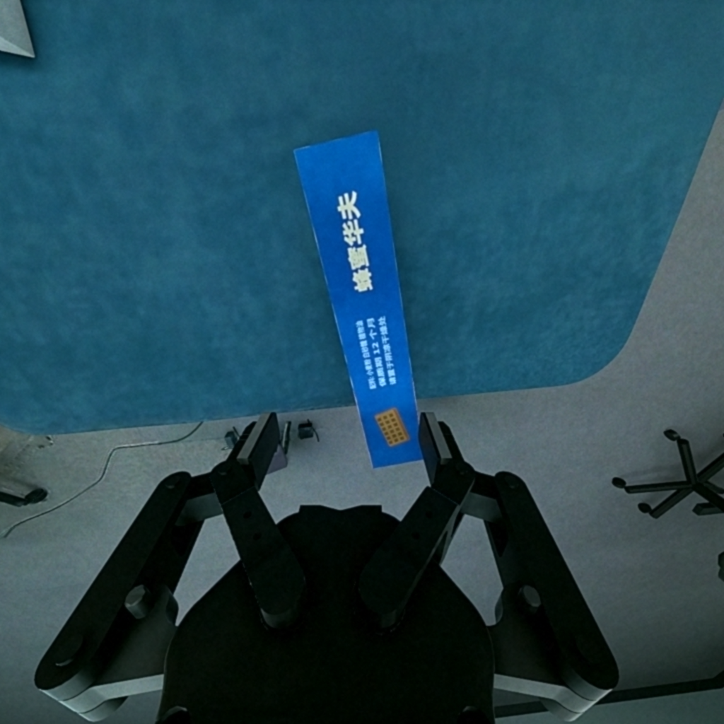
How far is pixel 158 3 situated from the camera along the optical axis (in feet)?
0.530

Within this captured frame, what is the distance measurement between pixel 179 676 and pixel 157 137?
28.8 centimetres

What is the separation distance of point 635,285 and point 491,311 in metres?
0.145

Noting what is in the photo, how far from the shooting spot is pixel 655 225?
0.774ft

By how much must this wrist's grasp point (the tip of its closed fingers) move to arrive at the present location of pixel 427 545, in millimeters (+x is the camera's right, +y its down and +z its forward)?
(28, 21, -82)

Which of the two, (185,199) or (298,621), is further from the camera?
(185,199)

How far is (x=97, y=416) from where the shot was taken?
0.922 feet

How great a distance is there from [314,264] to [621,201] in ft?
0.894

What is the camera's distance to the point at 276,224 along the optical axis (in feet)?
0.709

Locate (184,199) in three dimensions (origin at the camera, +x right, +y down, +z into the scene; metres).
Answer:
(-0.140, -0.128, 0.205)

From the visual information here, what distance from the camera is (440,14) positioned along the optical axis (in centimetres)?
17.1

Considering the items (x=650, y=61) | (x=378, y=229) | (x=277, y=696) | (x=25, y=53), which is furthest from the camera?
(x=650, y=61)

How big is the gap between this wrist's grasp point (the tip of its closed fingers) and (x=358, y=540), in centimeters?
7.9

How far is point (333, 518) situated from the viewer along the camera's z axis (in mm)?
93

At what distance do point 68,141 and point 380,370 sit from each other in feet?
0.907

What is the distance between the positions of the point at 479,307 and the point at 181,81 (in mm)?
288

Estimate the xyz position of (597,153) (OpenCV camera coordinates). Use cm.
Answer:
(19.1, -16.8, 21.0)

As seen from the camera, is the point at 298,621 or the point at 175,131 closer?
the point at 298,621

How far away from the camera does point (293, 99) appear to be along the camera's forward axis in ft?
0.604

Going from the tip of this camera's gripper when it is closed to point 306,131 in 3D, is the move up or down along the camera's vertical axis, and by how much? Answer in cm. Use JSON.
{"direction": "up", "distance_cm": 20.6}

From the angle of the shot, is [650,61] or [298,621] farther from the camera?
[650,61]

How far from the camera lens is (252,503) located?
0.092 m

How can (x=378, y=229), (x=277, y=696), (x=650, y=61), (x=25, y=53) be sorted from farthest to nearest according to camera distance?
1. (x=650, y=61)
2. (x=25, y=53)
3. (x=378, y=229)
4. (x=277, y=696)

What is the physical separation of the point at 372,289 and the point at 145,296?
0.217 metres

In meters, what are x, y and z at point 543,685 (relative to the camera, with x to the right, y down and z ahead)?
(0.045, 0.079, 0.064)

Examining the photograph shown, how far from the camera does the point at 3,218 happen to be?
0.202 meters

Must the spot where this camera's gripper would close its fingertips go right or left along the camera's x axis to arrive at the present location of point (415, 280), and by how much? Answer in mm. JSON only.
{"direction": "right", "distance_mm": 58}
